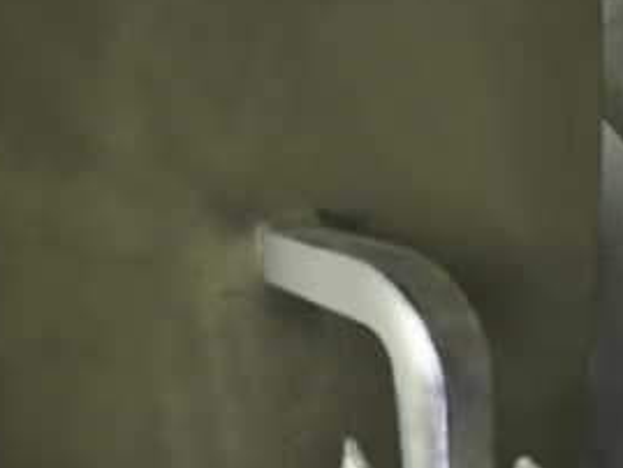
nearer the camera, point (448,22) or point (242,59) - Point (242,59).
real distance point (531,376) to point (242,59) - 95 mm.
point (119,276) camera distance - 66 mm.
